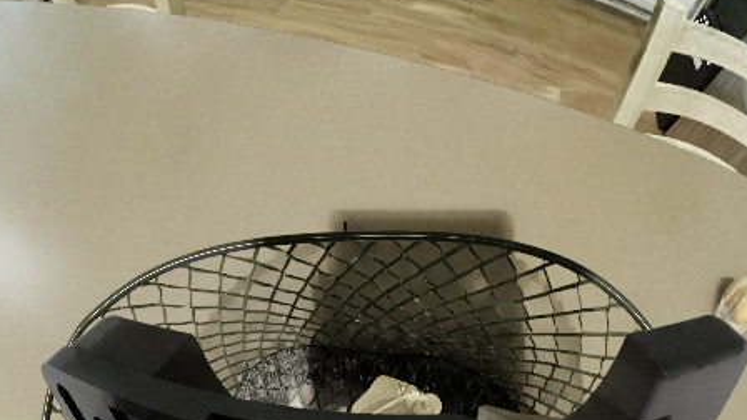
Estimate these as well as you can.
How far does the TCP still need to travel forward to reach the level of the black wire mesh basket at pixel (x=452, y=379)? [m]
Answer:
Looks like 0.037 m.
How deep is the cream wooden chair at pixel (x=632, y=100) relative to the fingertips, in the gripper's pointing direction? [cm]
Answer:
Something like 31.3 cm.
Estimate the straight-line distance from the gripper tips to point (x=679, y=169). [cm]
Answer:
26.6 cm away.
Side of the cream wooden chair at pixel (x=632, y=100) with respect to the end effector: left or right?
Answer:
I'd say right.
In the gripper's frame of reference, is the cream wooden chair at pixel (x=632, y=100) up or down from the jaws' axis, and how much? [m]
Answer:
For the arm to point straight at the cream wooden chair at pixel (x=632, y=100), its up/down shift in the gripper's frame is 0.122 m up.
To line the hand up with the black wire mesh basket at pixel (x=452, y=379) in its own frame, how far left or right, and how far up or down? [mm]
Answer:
The gripper should go 20 mm right and 14 mm down.
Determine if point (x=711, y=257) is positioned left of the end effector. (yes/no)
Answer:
no
